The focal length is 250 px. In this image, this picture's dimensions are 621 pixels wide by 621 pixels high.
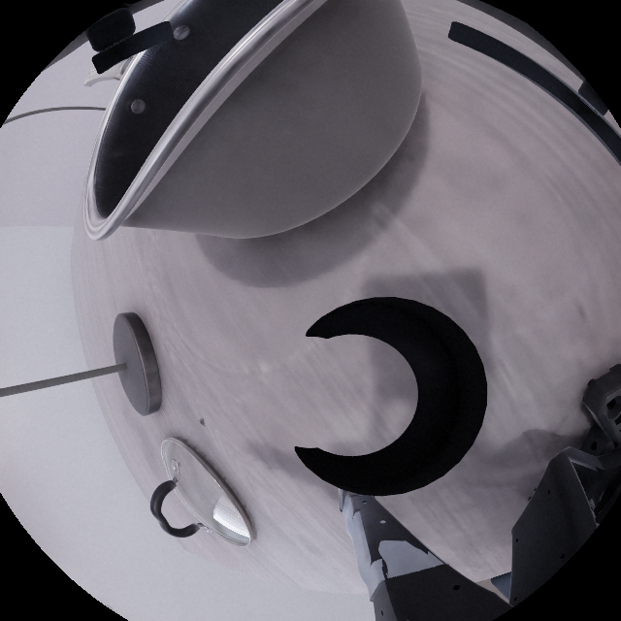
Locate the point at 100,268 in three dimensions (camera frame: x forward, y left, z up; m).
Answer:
(0.317, 0.364, 0.073)

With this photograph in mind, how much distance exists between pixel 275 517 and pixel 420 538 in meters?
0.11

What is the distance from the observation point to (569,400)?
0.06m

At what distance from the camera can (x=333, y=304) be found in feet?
0.35

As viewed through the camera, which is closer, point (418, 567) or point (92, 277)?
point (418, 567)

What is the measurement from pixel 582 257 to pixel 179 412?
0.29 m

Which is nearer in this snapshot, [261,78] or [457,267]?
[261,78]

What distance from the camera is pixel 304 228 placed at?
0.11 meters

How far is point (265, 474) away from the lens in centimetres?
14.3

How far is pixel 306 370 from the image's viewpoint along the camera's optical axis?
4.60 inches

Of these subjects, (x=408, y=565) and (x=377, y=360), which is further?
(x=377, y=360)

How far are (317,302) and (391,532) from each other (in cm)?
9.2

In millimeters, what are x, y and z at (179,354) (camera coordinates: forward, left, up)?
(178, 106, -35)

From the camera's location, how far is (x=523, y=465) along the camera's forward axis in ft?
0.21

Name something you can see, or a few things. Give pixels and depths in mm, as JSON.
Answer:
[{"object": "glass lid", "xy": [205, 490], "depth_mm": 165}]

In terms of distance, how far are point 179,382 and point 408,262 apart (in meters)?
0.19

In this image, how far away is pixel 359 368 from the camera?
4.05 inches

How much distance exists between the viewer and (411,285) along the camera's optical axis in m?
0.09
